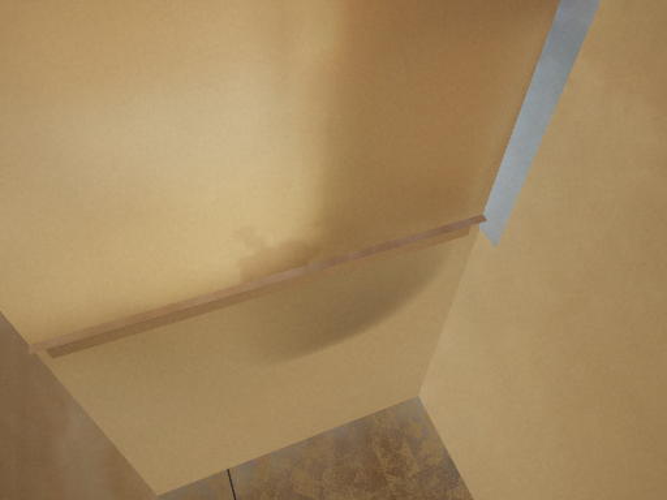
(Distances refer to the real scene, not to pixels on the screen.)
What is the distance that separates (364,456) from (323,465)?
0.358ft

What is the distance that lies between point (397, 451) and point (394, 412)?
0.107m

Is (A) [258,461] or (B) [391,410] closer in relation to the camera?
(A) [258,461]

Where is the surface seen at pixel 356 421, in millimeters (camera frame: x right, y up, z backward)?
(63, -473, -1382)

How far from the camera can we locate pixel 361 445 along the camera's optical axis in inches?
52.70

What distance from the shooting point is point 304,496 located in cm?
125.3

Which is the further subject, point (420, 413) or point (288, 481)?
point (420, 413)

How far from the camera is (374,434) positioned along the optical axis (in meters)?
1.360

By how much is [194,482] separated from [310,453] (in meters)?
0.300

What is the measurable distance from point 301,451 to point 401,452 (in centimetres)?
26.7

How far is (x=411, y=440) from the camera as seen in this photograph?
1.352m

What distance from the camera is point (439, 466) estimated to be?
51.56 inches

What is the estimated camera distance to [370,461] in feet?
4.308

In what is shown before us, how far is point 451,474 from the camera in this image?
1.298m

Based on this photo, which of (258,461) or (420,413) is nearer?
(258,461)

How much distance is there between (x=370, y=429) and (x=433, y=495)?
0.738 feet

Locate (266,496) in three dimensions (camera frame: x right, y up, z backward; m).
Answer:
(-0.168, -0.617, -1.250)

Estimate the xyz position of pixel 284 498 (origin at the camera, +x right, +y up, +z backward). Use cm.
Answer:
(-12.2, -62.0, -124.9)

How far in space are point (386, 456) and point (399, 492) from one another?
0.307ft

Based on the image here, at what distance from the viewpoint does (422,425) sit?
1381 mm

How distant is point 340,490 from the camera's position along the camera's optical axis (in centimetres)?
126.5
